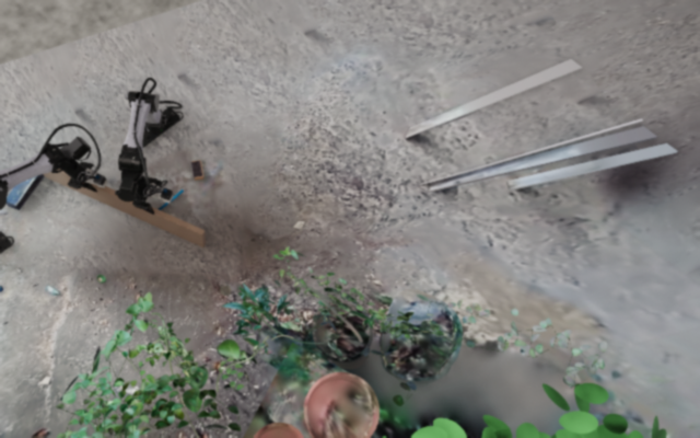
Prompt: Checking: how far is the light grey strip @ (562, 70) from my camera right now, in metres? No need to be exact. Return JSON.
Response: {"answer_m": 3.7}

Prompt: Which is the more faraway one, the pale grey strip @ (539, 177) or the terracotta pot @ (338, 404)? Return JSON.
Response: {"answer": "pale grey strip"}

Prompt: The spot at pixel (420, 347) closer than 1 m to the lens? Return JSON.
Response: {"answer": false}

Prompt: I'd like to know which is nearer the camera: the plant pot @ (354, 352) or the spot at pixel (572, 70). Return JSON.
Response: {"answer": "plant pot @ (354, 352)"}

Prompt: Is the distance from the camera to the spot at pixel (598, 134) smaller than the distance from the camera to the spot at pixel (353, 426)? Return JSON.
Response: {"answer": false}

Prompt: how about the spot at pixel (171, 112), is it farther than 1 m from the camera
Return JSON.
Response: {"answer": true}

